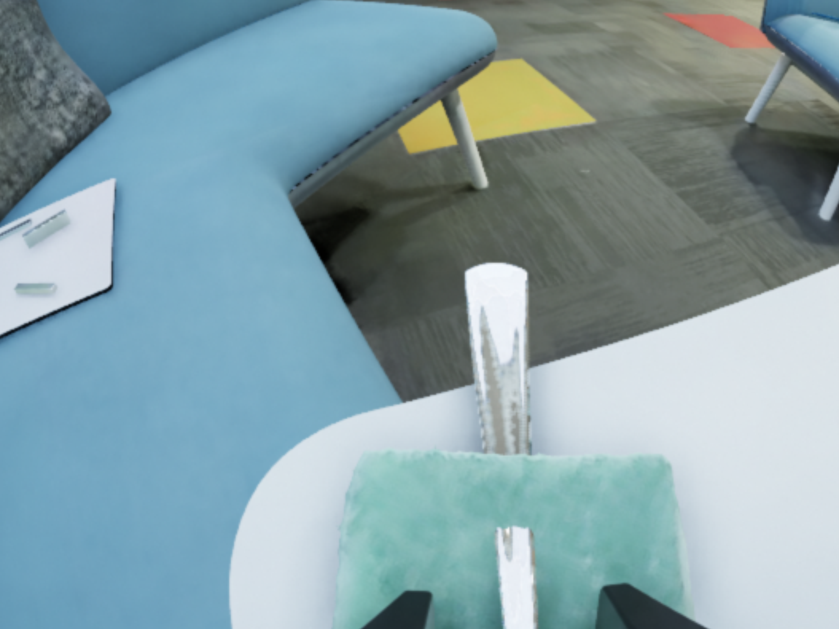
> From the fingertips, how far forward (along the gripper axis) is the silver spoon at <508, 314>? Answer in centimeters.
6.1
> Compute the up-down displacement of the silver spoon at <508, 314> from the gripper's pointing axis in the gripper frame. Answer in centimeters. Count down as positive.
-4.3
